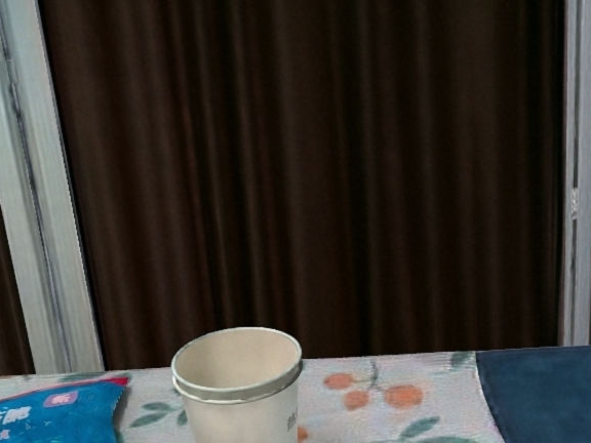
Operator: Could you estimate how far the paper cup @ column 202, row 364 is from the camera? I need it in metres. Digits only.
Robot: 0.496
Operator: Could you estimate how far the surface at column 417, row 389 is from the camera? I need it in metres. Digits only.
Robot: 0.579
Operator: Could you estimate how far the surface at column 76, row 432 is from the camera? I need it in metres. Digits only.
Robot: 0.522
